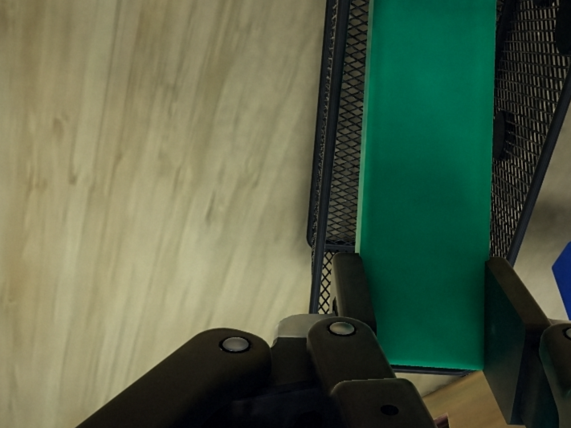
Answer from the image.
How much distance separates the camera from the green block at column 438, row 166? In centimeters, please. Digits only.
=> 16.7
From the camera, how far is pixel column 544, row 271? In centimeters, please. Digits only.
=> 30.2
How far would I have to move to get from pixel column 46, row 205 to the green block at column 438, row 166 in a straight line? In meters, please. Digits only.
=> 0.177
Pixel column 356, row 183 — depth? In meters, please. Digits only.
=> 0.272
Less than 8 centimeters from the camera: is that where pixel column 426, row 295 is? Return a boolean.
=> False
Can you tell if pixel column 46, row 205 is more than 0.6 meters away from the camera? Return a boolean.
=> False
